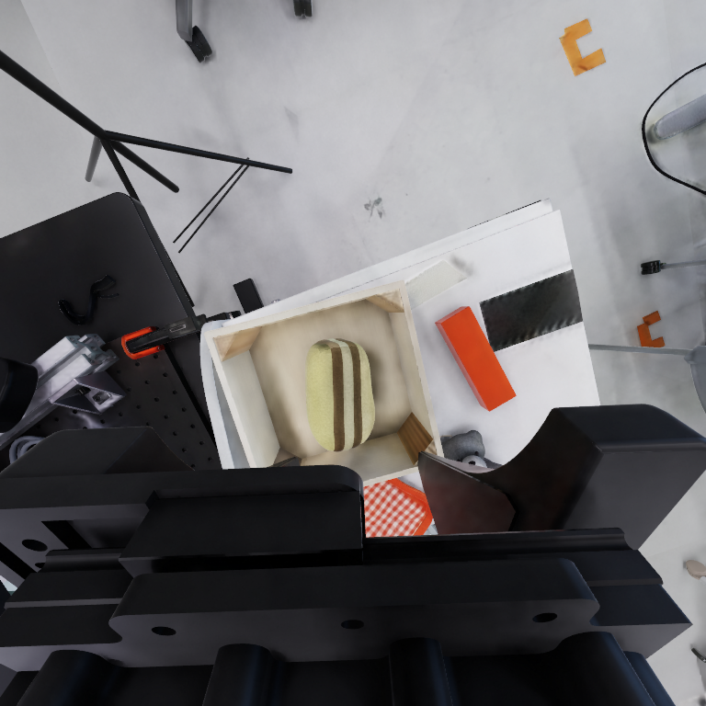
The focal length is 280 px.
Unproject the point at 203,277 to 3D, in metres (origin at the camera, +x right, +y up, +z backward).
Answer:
(-0.545, 0.277, -1.013)

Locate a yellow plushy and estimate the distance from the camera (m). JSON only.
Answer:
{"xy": [337, 373], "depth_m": 0.191}

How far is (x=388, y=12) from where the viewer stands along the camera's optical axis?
910 millimetres

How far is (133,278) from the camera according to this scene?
1.130ft

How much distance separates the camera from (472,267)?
0.239 m

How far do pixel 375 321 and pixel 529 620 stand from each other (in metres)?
0.215

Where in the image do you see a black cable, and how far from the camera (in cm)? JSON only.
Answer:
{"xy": [62, 304], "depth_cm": 34.1}

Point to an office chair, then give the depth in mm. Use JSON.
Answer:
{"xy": [187, 31], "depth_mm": 812}

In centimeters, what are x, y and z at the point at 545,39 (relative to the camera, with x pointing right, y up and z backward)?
(65.5, 106.7, -94.4)

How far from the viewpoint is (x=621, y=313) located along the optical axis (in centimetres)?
111.0

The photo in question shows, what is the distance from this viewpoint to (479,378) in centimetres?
23.7

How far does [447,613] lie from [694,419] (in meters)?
1.898

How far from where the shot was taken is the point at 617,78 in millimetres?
974

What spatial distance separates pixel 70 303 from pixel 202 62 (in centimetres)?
106.0

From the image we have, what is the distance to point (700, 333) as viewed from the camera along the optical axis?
1140 millimetres

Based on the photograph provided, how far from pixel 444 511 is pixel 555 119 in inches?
56.01

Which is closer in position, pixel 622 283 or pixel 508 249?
pixel 508 249

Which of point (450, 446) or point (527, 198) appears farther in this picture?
point (527, 198)

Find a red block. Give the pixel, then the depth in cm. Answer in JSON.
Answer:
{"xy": [461, 332], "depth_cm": 23.0}

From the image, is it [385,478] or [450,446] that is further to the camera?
[450,446]

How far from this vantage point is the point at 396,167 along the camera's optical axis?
986mm
